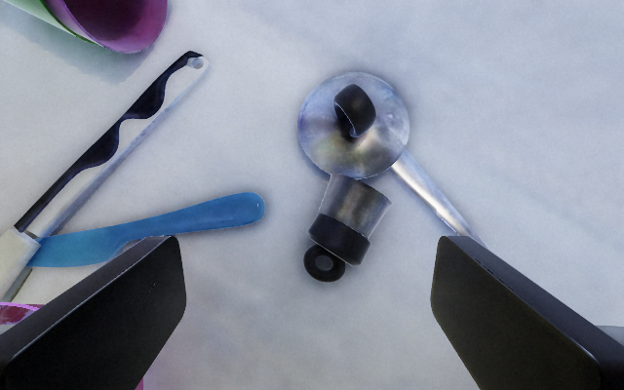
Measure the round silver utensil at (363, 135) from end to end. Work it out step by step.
Real span: about 7.7 cm
Edge pixels: (314, 87), (392, 164)
Apparent span = sqrt((392 - 314)^2 + (164 - 87)^2) = 110 px
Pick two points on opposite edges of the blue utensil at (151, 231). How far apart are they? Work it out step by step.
Real span: about 15.3 cm
Edge pixels: (30, 259), (265, 206)
Apparent span = sqrt((265 - 30)^2 + (259 - 206)^2) = 241 px
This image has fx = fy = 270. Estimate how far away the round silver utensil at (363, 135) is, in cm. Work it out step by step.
Depth = focal length * real span / apparent span = 270 * 7.7 / 110 = 18.9 cm
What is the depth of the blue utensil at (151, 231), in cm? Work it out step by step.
Depth = focal length * real span / apparent span = 270 * 15.3 / 241 = 17.1 cm
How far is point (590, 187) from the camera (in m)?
0.182
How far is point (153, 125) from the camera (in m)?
0.191
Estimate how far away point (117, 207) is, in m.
0.183
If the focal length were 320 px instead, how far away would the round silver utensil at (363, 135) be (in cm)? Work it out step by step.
Depth = focal length * real span / apparent span = 320 * 7.7 / 110 = 22.4 cm
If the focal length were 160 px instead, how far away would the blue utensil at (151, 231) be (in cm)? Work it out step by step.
Depth = focal length * real span / apparent span = 160 * 15.3 / 241 = 10.2 cm
